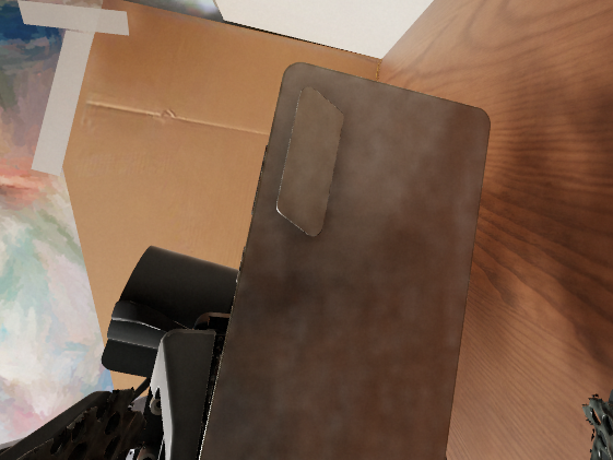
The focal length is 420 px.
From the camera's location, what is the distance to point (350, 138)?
132 mm

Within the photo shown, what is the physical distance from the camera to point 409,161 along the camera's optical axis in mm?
134

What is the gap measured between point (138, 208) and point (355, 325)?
0.91 metres

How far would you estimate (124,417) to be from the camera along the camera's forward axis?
9.8 cm

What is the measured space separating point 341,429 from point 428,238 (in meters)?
0.06

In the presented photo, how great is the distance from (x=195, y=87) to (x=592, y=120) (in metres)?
0.86

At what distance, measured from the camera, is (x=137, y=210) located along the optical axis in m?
0.98

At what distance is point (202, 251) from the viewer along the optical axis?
38.94 inches

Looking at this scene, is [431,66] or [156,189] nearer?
[431,66]

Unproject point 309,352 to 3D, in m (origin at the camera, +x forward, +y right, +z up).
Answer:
(0.137, 0.003, -0.035)

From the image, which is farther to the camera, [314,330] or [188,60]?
[188,60]

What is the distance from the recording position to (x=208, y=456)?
13.6 centimetres

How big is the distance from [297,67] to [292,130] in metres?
0.02

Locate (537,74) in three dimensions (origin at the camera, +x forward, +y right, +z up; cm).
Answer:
(27.2, 17.0, 11.5)

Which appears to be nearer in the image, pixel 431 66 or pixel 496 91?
pixel 496 91

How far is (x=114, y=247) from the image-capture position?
3.251ft

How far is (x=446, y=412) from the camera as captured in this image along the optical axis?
142 mm
